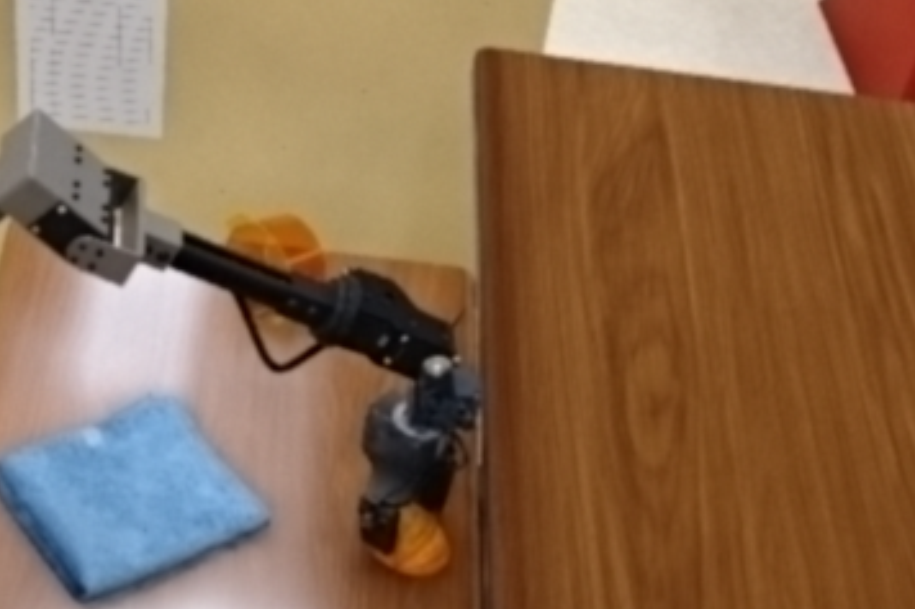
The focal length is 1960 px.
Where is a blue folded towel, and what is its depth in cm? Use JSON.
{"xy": [96, 528], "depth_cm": 136.7}
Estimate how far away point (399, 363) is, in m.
1.294
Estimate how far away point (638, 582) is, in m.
1.291
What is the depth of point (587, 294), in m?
1.499
